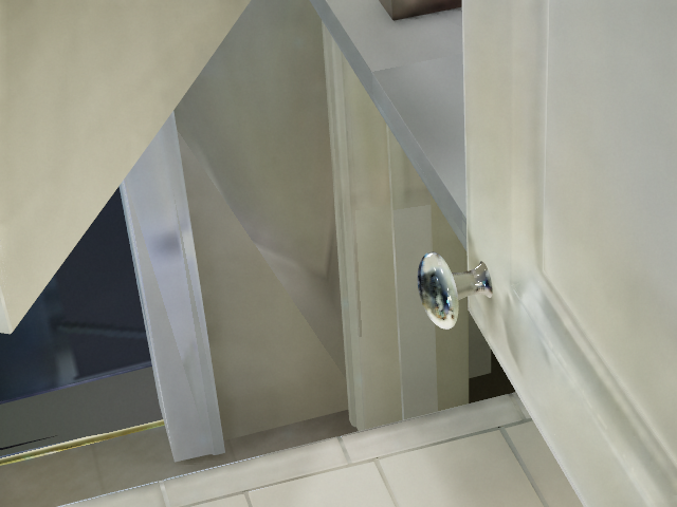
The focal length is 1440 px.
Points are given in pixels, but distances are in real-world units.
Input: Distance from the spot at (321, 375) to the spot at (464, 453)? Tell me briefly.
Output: Close to 132 cm.
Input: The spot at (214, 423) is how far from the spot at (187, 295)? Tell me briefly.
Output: About 28 cm, straight-line.
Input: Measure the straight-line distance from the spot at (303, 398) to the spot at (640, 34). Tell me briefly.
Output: About 217 cm apart.
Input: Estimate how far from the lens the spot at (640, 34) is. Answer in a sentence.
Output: The camera is 38 cm from the spot at (640, 34).
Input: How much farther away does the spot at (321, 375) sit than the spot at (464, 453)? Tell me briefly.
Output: 131 cm farther.
